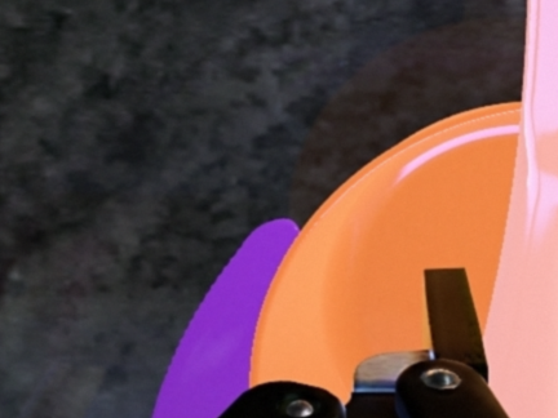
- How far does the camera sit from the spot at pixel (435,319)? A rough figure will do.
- approximately 14 cm
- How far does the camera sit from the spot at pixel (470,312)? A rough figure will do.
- approximately 15 cm
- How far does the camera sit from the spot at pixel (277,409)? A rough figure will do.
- approximately 12 cm
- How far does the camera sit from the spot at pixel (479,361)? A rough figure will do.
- approximately 13 cm
